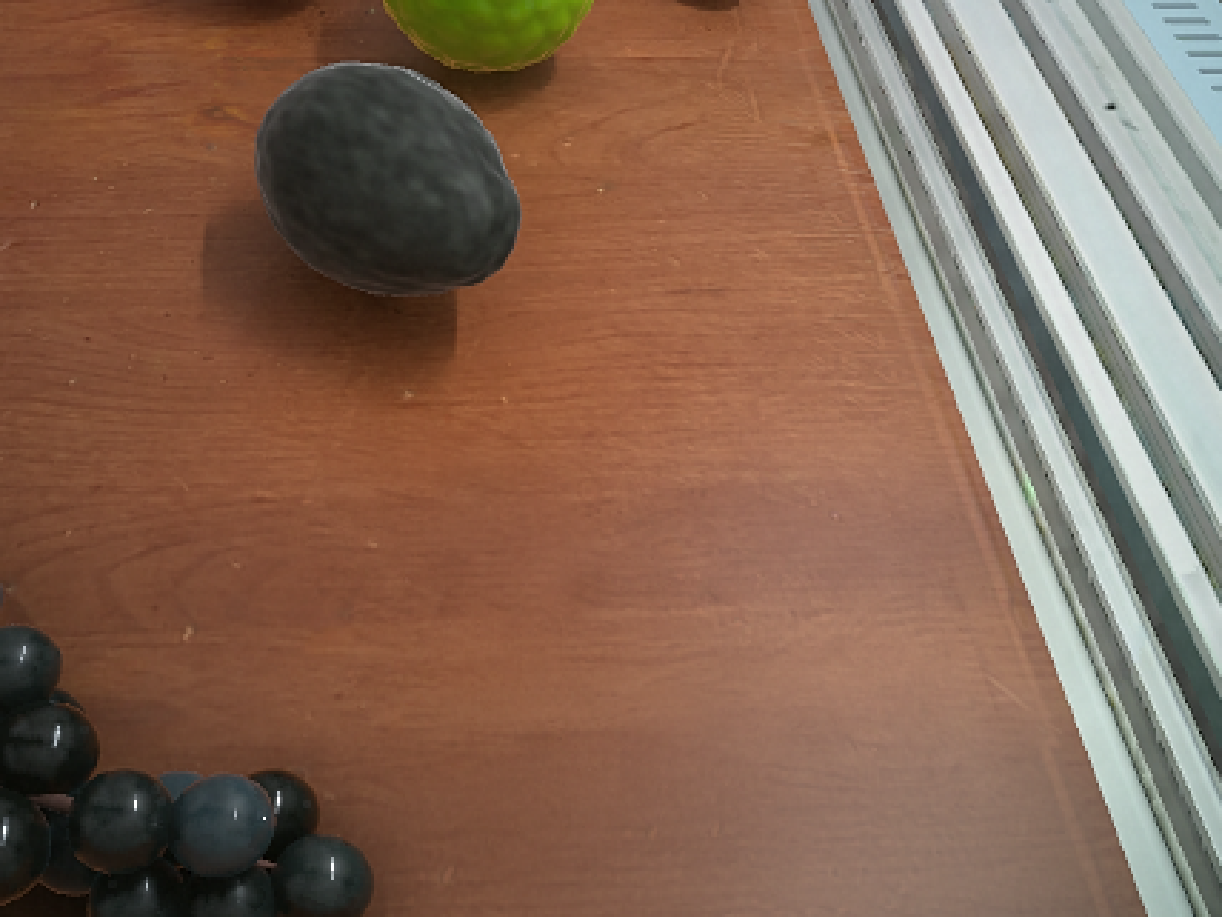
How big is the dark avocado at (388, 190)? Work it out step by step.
True span ≈ 5.9 cm
Edge pixels: (388, 66), (388, 294)
Apparent span = 294 - 66 = 228 px
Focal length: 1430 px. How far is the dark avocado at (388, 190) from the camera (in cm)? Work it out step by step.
Depth = focal length * true span / apparent span = 1430 * 5.9 / 228 = 37.0 cm
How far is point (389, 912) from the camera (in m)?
0.275
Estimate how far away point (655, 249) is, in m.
0.419
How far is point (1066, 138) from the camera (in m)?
0.473
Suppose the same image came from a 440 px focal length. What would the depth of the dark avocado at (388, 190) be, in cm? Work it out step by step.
Depth = focal length * true span / apparent span = 440 * 5.9 / 228 = 11.4 cm
